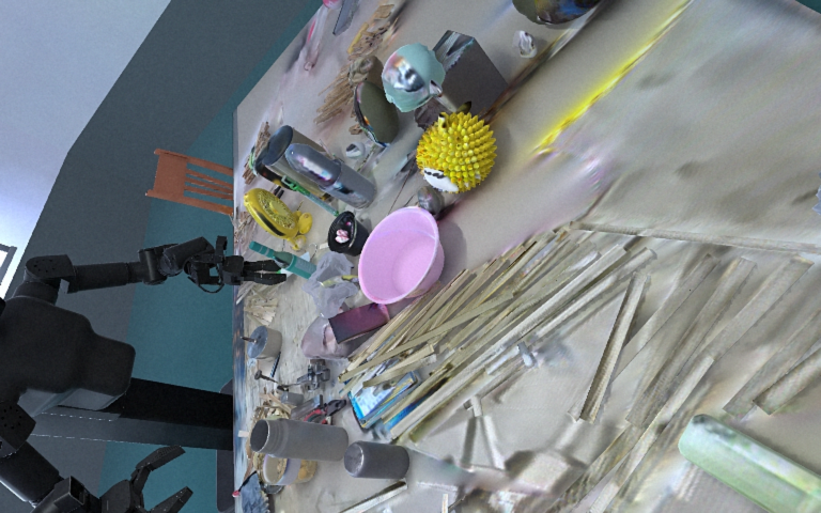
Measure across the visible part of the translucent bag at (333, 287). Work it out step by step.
Real size ~ 10.9 cm
Endpoints: (315, 270), (345, 298)
Apparent size = sqrt((345 - 315)**2 + (298 - 270)**2) = 41 px
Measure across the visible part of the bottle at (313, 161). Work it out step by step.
Real size ~ 14.6 cm
Endpoints: (295, 143), (335, 182)
Apparent size = sqrt((335 - 295)**2 + (182 - 143)**2) = 56 px
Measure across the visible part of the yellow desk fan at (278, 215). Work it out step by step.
Real size ~ 23.1 cm
Endpoints: (245, 193), (305, 234)
Apparent size = sqrt((305 - 245)**2 + (234 - 193)**2) = 73 px
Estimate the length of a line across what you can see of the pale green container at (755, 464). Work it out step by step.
Real size ~ 6.4 cm
Endpoints: (740, 493), (766, 446)
Apparent size = sqrt((766 - 740)**2 + (493 - 446)**2) = 54 px
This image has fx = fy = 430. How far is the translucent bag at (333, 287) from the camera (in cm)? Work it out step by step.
Distance = focal length * real size / apparent size = 430 * 10.9 / 41 = 114.3 cm
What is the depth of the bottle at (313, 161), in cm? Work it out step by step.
Distance = focal length * real size / apparent size = 430 * 14.6 / 56 = 112.1 cm
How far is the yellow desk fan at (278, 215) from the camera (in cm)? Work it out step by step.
Distance = focal length * real size / apparent size = 430 * 23.1 / 73 = 136.1 cm
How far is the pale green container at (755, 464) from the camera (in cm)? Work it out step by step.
Distance = focal length * real size / apparent size = 430 * 6.4 / 54 = 51.0 cm
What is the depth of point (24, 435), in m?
1.019
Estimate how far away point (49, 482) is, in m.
1.084
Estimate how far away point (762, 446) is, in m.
0.512
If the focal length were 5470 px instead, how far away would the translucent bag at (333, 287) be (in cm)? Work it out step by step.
Distance = focal length * real size / apparent size = 5470 * 10.9 / 41 = 1454.2 cm
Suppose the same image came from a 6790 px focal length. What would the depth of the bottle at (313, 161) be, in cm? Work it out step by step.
Distance = focal length * real size / apparent size = 6790 * 14.6 / 56 = 1770.2 cm
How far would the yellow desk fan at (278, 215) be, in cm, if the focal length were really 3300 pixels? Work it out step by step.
Distance = focal length * real size / apparent size = 3300 * 23.1 / 73 = 1044.2 cm
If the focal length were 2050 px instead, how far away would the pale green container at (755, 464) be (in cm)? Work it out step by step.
Distance = focal length * real size / apparent size = 2050 * 6.4 / 54 = 243.0 cm
